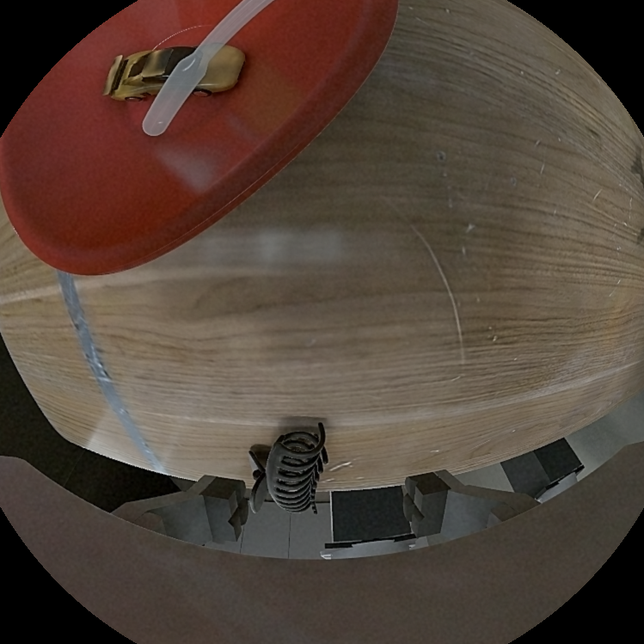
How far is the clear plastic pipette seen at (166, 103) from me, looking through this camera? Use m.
That's 0.058 m.

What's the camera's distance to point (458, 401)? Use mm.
159 mm from the camera.

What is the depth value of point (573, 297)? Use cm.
The camera is 12.2 cm from point (573, 297).

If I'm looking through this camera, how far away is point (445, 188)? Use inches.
It's about 3.8 in away.

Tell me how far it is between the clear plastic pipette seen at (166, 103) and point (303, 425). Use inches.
I get 7.5 in.

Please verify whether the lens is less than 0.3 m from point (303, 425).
yes

